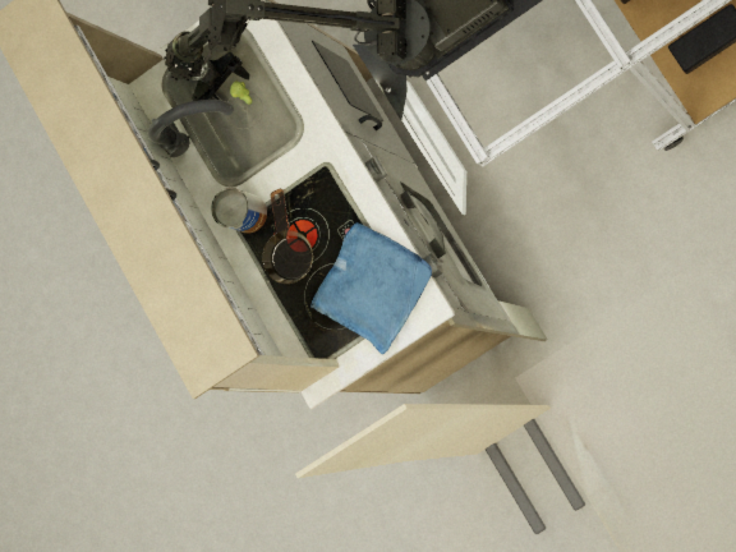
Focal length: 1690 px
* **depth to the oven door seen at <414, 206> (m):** 2.84
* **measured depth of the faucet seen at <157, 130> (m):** 2.67
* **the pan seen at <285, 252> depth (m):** 2.73
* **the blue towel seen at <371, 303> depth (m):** 2.67
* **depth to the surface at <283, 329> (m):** 2.73
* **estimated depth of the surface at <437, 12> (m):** 2.57
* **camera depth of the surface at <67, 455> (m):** 3.60
